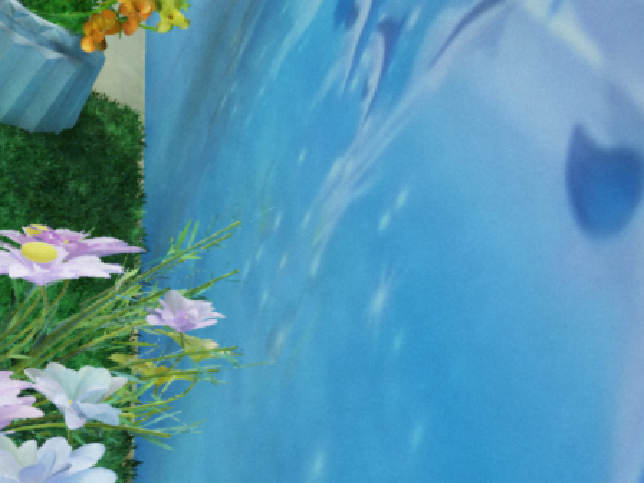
Input: How far does the surface at (3, 137) lie from the point of view of this shot? Measure in m.
Output: Roughly 0.539 m
Input: How far does the white pot at (36, 38) lie from the point of view of this shot? Measure in m.
Output: Roughly 0.532 m
Input: How far does the surface at (137, 132) lie from the point of view of this shot? Measure in m.
Output: Roughly 0.649 m
